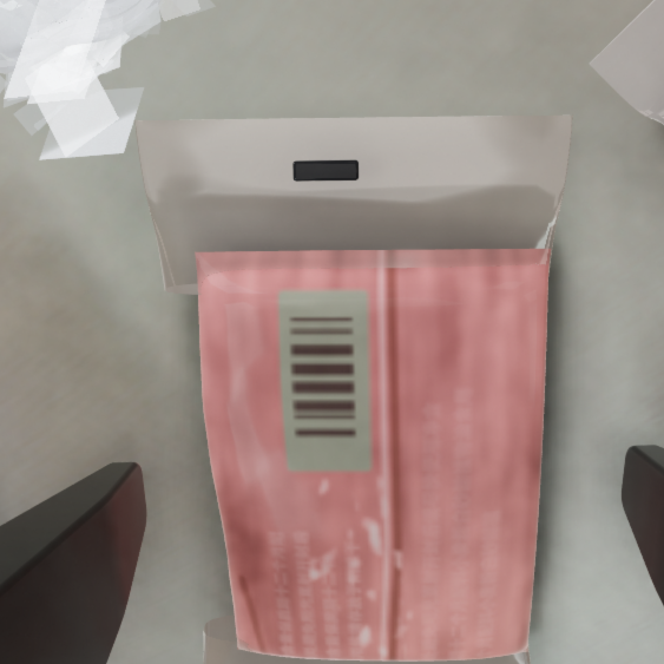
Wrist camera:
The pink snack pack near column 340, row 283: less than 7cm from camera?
No
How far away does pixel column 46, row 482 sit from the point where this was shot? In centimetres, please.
13.4
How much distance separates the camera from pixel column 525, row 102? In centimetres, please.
10.7
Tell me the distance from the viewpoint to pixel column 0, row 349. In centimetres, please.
12.8
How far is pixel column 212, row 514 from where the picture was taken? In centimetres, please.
13.3
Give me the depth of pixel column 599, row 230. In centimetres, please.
11.1
